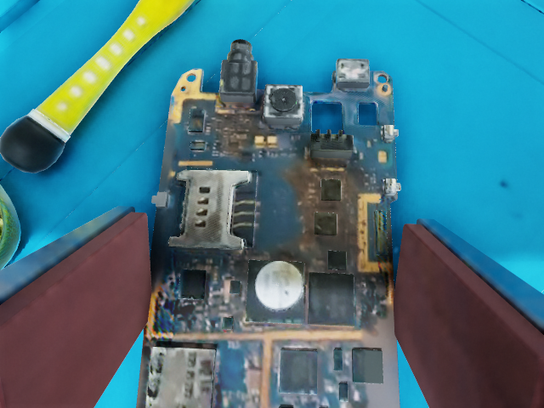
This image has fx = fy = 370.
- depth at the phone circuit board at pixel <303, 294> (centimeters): 7.8
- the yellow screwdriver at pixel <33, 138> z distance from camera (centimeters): 8.6
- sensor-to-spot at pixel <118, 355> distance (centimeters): 6.4
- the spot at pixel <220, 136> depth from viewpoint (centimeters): 8.9
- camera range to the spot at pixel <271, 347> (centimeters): 7.6
